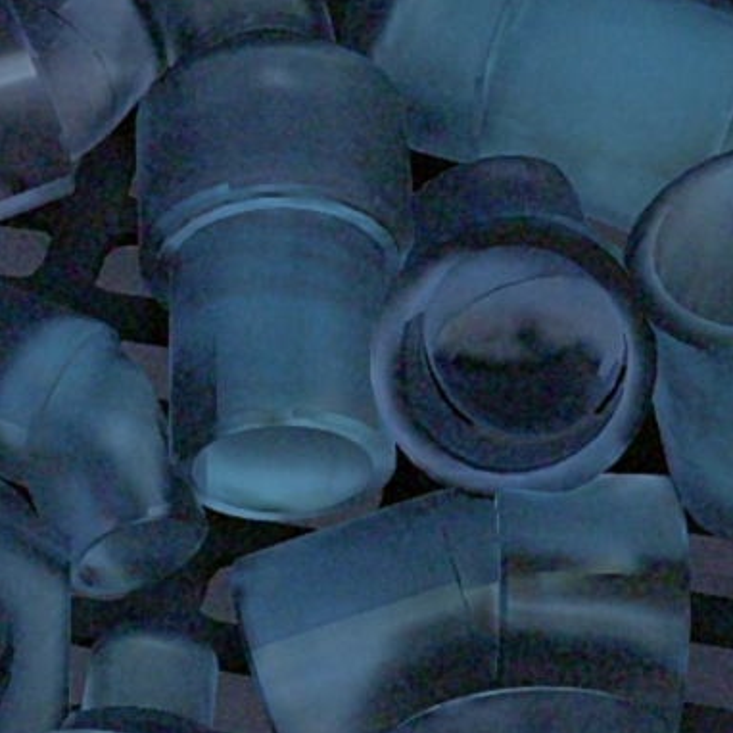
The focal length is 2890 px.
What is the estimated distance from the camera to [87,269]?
0.407 m

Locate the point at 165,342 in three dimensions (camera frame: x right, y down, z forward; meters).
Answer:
(-0.028, -0.003, 0.401)

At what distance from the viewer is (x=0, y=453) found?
1.227ft

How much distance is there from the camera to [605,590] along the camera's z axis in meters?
0.332

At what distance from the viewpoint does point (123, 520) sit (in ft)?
1.185

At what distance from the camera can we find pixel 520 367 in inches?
14.47

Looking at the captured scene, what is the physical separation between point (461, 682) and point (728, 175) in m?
0.071

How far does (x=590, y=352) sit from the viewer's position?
37.0 centimetres

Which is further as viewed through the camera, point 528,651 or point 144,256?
point 144,256

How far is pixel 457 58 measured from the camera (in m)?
0.388

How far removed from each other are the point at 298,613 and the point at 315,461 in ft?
0.154

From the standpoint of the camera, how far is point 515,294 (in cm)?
36.9

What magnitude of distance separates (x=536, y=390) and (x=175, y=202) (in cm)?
5.2

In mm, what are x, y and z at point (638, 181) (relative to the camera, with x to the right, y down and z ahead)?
(36, -24, 381)

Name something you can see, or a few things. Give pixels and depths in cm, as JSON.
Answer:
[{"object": "pipe fitting", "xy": [484, 265], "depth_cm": 37.2}]

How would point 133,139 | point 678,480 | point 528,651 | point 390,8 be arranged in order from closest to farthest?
1. point 528,651
2. point 678,480
3. point 390,8
4. point 133,139

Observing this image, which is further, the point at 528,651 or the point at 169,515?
the point at 169,515

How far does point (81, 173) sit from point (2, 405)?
0.057 metres
